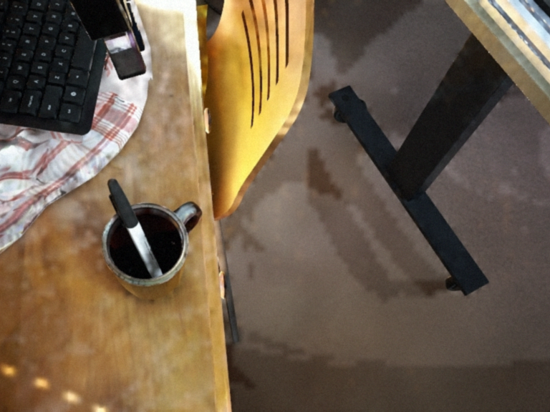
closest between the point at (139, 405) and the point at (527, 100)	the point at (139, 405)
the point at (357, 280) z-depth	53.7 in
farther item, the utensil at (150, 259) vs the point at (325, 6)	the point at (325, 6)
